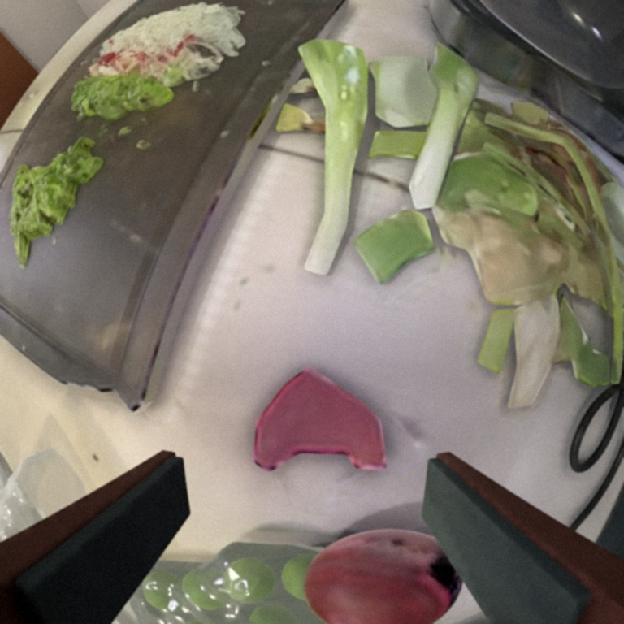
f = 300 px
The olive-green vegetable scrap located at x=535, y=112 appears at a camera distance of 12.3 centimeters.
The direct distance between point x=468, y=132 and the olive-green vegetable scrap located at x=535, y=112 works out to 5.6 centimeters.
Going straight from point x=270, y=29 to the green vegetable scrap located at x=497, y=335 covers 22.2 centimeters.
Point x=45, y=104 lies at roughly 13.3 centimeters from the camera.
In camera coordinates, the green vegetable scrap located at x=497, y=335 has a depth of 12.5 centimeters.
